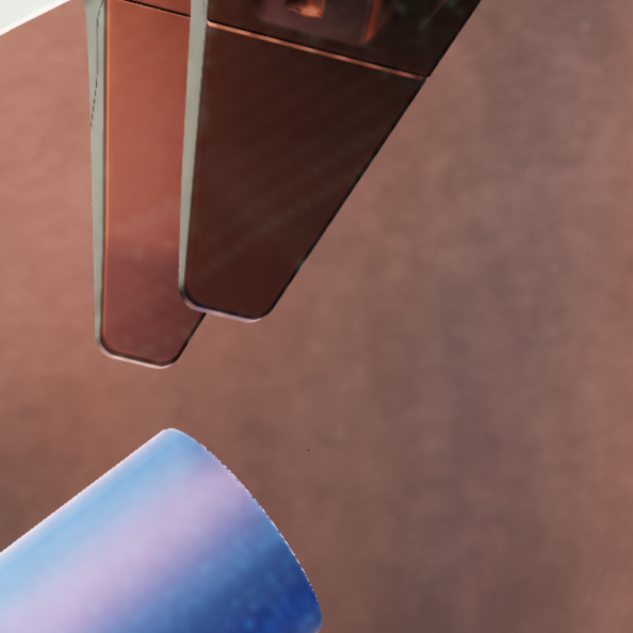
Prompt: From where this photo was taken, how far away is the point at <243, 135>? Give it in centimetres.
Response: 43.2 cm or so.

Prompt: Estimate how far from the lens the point at <110, 504> is. Give it in centimetres.
Response: Maybe 44.9 cm.

Prompt: Find the distance between the point at <497, 428> and the camera. Give it in centimetres.
Response: Around 65.5 cm.

Prompt: Depth to the point at <616, 206>, please. Give it in centimetres.
Response: Approximately 68.6 cm.

Prompt: The point at <444, 180> from the point at <261, 435>, distance? Give it in centimetres.
Response: About 7.0 cm.

